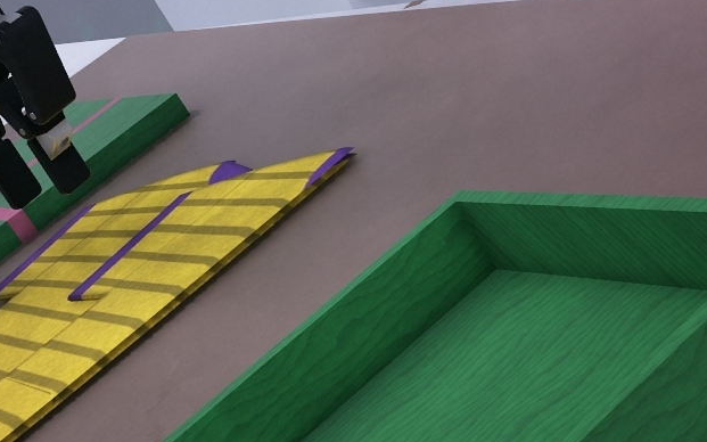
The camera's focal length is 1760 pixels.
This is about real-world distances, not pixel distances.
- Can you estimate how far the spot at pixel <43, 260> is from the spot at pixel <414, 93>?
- 11.2 inches
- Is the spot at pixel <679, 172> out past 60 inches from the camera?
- no
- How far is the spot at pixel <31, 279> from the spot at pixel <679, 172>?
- 20.7 inches
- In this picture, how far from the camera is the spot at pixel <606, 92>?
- 33.9 inches
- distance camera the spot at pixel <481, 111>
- 37.1 inches
